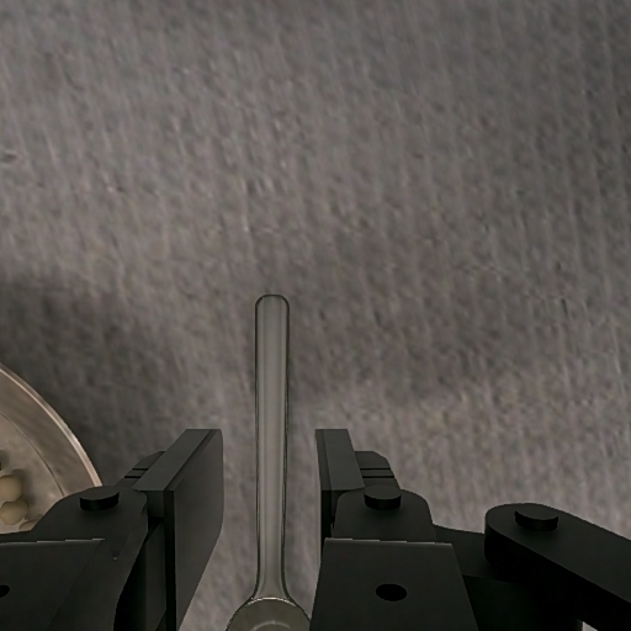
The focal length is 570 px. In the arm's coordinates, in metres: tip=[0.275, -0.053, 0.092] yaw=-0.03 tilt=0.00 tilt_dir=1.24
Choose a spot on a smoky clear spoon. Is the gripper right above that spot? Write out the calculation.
Smoky clear spoon: pixel (275, 608)
Spot straight below the gripper: (281, 421)
Offset right in the image ≈ -0.002 m
Offset up in the image ≈ -0.056 m
Image right, in the arm's axes = (cos(yaw), sin(yaw)) = (cos(-0.03), sin(-0.03)) = (1.000, -0.030)
Image up, in the arm's axes = (-sin(yaw), cos(yaw)) = (0.030, 1.000)
Move = offset right × image right + offset up × image up = -0.002 × (1.000, -0.030) + (-0.056) × (0.030, 1.000) = (-0.004, -0.056) m
Target = tip + move = (0.275, -0.053) + (-0.004, -0.056) = (0.271, -0.109) m
Distance to move = √((-0.004)² + (-0.056)²) = 0.056 m
Lined up (within 0.02 m)? 0.056 ≥ 0.02, so no
